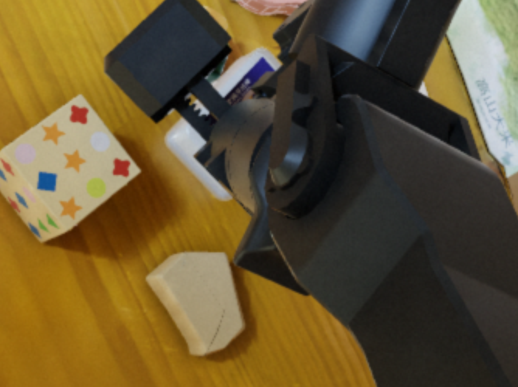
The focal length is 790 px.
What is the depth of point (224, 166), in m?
0.370
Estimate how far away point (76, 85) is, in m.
0.501
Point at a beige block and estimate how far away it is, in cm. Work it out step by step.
Position in the image: (197, 315)
Edge pixels: (178, 254), (231, 341)
Apparent span = √((231 − 178)² + (341 − 254)²) = 102 px
True span ≈ 6.3 cm
Distance = focal length × true span / apparent span = 790 × 6.3 / 102 = 48.8 cm
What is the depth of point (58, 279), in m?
0.470
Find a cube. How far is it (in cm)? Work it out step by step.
Position in the image: (72, 147)
Edge pixels: (13, 207), (110, 131)
Apparent span = √((110 − 13)² + (207 − 131)²) = 123 px
True span ≈ 7.4 cm
Distance = focal length × true span / apparent span = 790 × 7.4 / 123 = 47.5 cm
